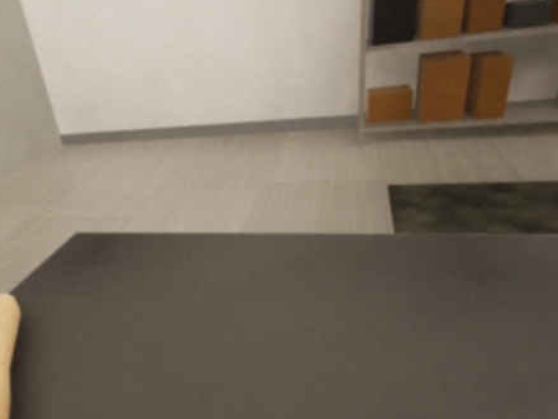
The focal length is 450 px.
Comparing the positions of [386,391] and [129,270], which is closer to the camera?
[386,391]

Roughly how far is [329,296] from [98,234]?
0.16 m

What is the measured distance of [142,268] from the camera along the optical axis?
0.24 metres

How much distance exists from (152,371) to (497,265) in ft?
0.54

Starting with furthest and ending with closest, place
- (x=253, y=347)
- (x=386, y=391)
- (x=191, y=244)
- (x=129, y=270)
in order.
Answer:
1. (x=191, y=244)
2. (x=129, y=270)
3. (x=253, y=347)
4. (x=386, y=391)

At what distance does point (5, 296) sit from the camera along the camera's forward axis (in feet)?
0.64

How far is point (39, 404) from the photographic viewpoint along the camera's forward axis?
0.15m

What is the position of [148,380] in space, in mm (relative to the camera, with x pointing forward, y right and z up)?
(161, -50, -65)

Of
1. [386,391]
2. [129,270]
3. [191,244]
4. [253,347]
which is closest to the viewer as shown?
[386,391]

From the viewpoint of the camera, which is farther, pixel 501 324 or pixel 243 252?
pixel 243 252

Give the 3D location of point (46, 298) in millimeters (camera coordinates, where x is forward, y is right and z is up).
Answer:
(217, -121, -46)

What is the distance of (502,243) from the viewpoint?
0.24 metres

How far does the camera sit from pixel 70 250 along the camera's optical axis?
265mm

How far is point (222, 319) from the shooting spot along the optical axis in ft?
0.64

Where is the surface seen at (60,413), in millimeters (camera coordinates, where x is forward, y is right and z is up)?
(147, -79, -74)

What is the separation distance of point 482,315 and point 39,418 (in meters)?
0.17

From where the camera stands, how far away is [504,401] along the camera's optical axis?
0.15 meters

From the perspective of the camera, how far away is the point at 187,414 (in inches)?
5.75

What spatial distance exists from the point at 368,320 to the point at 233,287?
6.5 centimetres

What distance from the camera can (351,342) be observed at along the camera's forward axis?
17.8 centimetres

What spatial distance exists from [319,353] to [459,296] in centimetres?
7.0

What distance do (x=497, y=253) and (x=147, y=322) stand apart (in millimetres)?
170

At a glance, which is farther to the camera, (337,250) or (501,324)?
(337,250)
